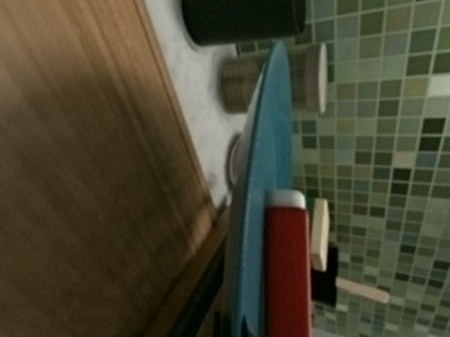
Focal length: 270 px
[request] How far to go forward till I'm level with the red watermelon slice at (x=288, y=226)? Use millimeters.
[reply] around 90 millimeters
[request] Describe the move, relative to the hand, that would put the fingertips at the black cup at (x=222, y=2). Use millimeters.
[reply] left by 0 millimeters, up by 219 millimeters and forward by 219 millimeters
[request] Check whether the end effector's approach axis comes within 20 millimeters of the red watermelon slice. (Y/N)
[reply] N
